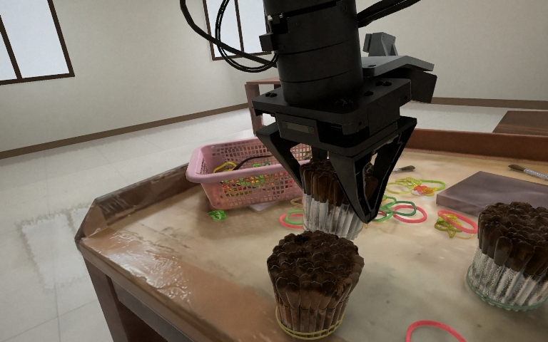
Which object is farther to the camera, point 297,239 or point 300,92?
point 297,239

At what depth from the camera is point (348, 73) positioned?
0.681 feet

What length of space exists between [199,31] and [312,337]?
28.4cm

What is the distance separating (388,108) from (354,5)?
0.217ft

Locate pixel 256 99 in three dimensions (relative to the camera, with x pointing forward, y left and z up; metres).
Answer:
(0.257, 0.014, 0.056)

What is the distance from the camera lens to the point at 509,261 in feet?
0.708

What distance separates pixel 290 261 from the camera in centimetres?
21.4

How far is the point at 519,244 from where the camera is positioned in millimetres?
207

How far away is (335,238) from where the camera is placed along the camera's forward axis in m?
0.237

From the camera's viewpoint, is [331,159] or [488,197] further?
[488,197]

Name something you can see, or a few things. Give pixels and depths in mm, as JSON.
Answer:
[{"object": "red rubber band", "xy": [454, 334], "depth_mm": 214}, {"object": "pink basket", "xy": [205, 169], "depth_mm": 485}, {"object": "rubber bands", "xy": [419, 188], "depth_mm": 413}]

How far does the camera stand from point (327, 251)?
0.221m

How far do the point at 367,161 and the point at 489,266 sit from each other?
0.120 meters

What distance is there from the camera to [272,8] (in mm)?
198

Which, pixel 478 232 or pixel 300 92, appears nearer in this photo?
pixel 300 92

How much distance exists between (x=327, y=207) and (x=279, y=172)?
0.142 m

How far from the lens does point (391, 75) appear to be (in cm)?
25.6

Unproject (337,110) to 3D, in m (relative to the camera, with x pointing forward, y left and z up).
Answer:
(0.193, -0.037, 0.036)
